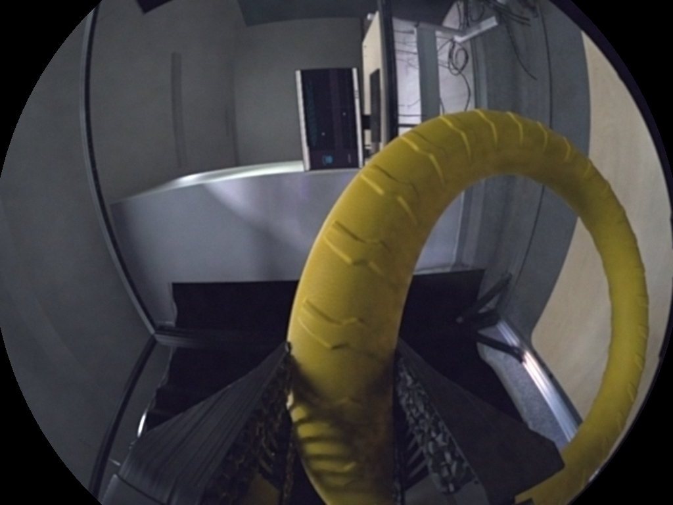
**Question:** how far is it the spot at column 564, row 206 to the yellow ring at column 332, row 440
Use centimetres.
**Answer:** Estimated: 120.3cm.

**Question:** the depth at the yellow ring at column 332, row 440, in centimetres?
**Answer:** The depth is 5.8cm.

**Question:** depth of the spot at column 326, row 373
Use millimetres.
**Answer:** Looks like 64mm.

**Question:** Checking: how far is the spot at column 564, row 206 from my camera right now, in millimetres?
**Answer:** About 683mm.

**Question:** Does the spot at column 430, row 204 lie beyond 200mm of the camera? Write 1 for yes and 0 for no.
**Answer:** 0

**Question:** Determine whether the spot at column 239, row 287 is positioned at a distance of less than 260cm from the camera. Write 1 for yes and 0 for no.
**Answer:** 1

